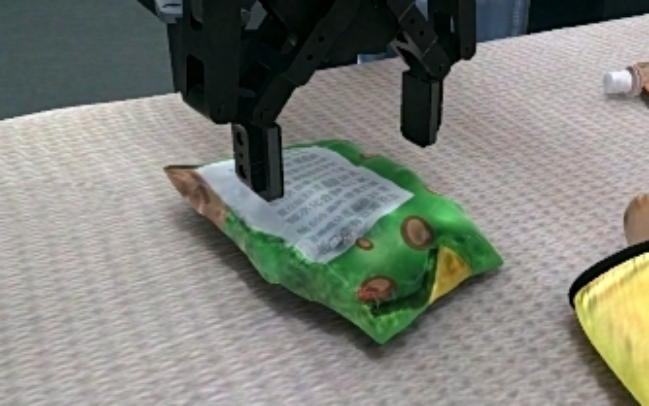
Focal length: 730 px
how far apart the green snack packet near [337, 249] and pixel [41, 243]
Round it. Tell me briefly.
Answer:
It's about 16 cm.
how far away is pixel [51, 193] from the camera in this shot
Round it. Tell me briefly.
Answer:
Somewhere near 44 cm.
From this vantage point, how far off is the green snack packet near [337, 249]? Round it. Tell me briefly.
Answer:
33 cm from the camera.
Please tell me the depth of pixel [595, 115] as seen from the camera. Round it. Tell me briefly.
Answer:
I'd estimate 52 cm.
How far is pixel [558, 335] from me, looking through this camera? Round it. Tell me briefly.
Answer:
Around 31 cm.
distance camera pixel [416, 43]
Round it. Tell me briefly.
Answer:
34 cm from the camera.
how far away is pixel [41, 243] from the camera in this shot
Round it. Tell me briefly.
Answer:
Looks like 40 cm.
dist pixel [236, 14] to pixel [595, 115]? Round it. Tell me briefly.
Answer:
~32 cm
